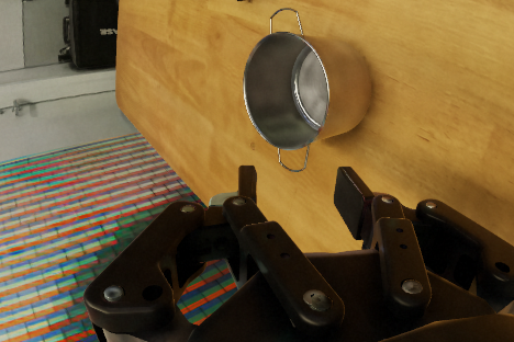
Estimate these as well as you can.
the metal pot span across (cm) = 10.8
